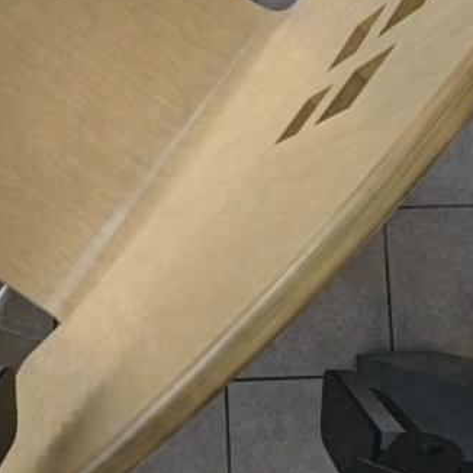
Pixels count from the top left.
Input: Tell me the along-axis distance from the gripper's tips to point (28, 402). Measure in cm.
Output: Approx. 6.7cm
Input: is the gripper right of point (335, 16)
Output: No
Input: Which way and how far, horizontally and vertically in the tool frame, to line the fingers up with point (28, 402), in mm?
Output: Left by 61mm, down by 35mm
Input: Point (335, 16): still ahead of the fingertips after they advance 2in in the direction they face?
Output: Yes
